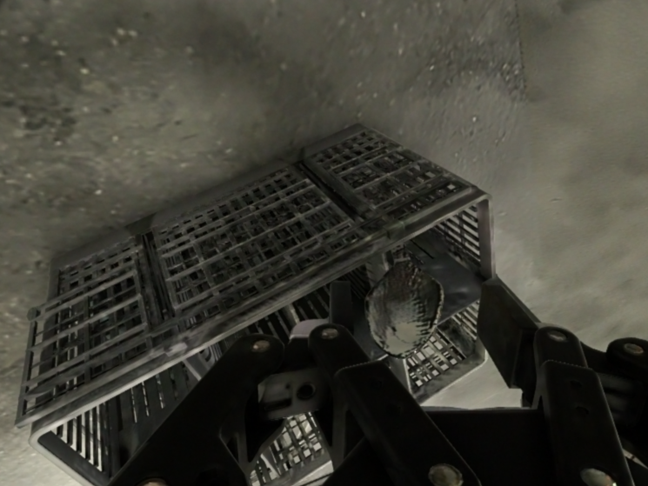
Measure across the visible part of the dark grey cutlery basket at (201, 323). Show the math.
True size ≈ 22.6 cm
Edge pixels: (18, 427), (493, 217)
Apparent size = √((493 - 18)² + (427 - 217)²) = 519 px
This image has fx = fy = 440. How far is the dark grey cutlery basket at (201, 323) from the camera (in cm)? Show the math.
Depth = focal length · true size / apparent size = 440 · 22.6 / 519 = 19.2 cm
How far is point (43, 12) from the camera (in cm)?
19.0
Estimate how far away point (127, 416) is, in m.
0.25
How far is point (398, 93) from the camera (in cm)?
29.6
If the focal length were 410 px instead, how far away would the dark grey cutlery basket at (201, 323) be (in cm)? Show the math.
Depth = focal length · true size / apparent size = 410 · 22.6 / 519 = 17.9 cm
